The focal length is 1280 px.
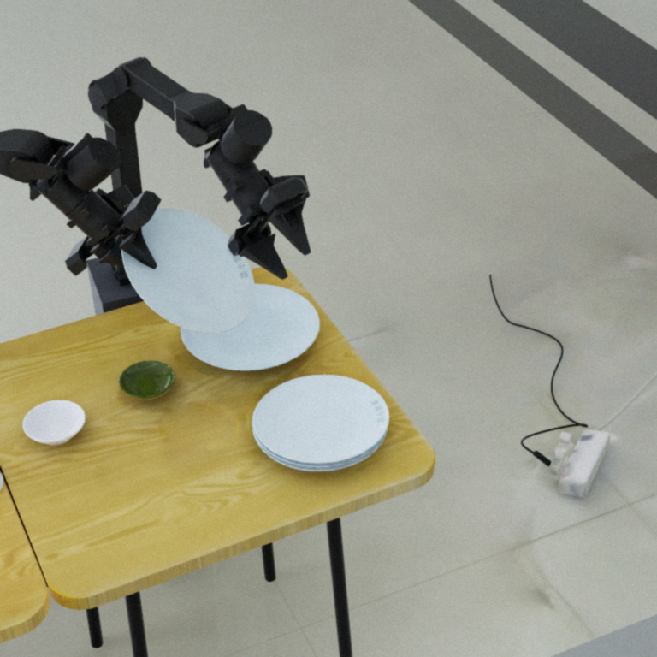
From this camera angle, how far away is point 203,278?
2.032 metres

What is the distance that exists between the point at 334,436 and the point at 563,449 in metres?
1.068

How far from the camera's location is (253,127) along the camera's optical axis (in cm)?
179.6

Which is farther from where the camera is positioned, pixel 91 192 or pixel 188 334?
pixel 188 334

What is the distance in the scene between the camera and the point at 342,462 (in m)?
1.873

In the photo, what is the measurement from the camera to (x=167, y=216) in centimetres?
204.2

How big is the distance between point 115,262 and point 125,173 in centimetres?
23.6

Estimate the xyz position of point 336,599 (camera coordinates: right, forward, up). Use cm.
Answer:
(1.4, 217.4, -45.9)

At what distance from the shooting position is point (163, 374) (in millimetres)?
2068

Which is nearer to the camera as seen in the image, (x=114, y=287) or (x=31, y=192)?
(x=31, y=192)

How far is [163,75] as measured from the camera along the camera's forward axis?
195.4 cm

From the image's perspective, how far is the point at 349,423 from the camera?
1947 millimetres

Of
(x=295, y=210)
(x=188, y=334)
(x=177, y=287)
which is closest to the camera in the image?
(x=295, y=210)

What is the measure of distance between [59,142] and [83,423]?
426 mm

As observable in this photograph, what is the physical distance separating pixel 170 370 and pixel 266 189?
374 mm

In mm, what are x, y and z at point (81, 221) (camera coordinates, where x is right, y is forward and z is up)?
(-370, 1924, 160)

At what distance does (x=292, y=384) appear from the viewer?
6.591ft
